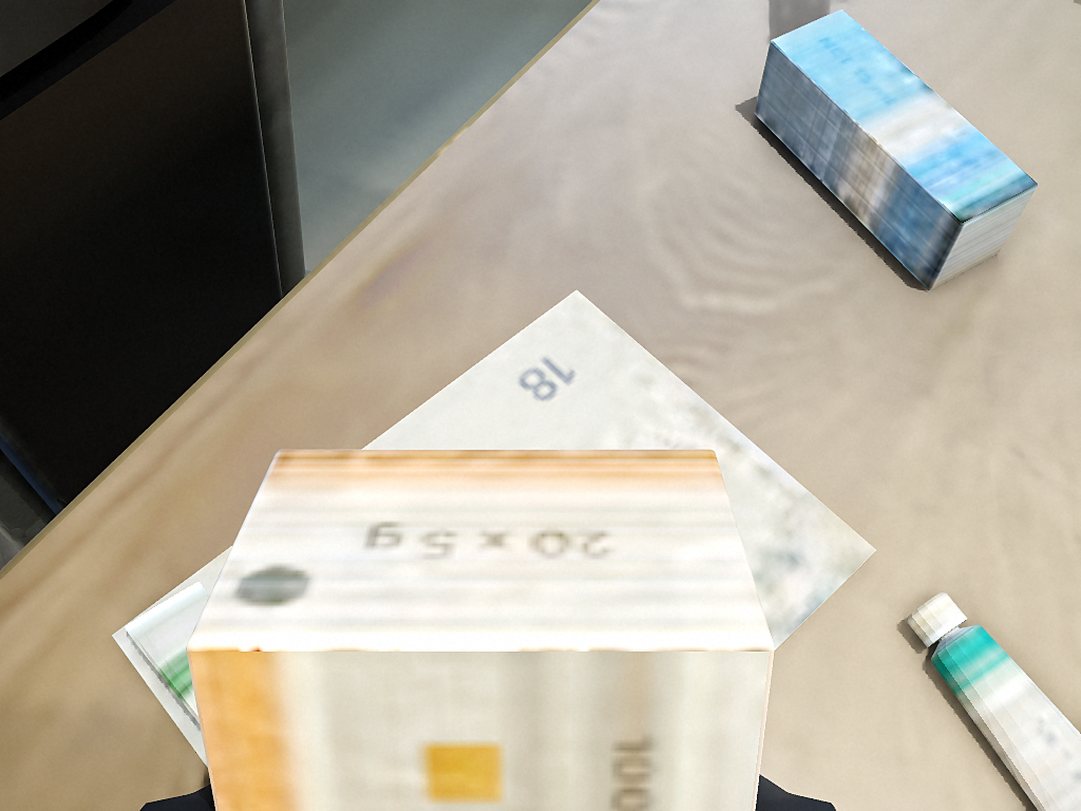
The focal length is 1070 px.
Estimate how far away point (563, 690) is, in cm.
13.9
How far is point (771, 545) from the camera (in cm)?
37.8
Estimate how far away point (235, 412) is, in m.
0.408
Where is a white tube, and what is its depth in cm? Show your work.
Pixel: (1047, 774)
Edges: (988, 740), (1047, 697)
Apparent size = sqrt((1047 - 988)**2 + (740 - 697)**2) = 73 px
Physical size ~ 2.3 cm
Depth = focal length * physical size / apparent size = 1070 * 2.3 / 73 = 33.7 cm
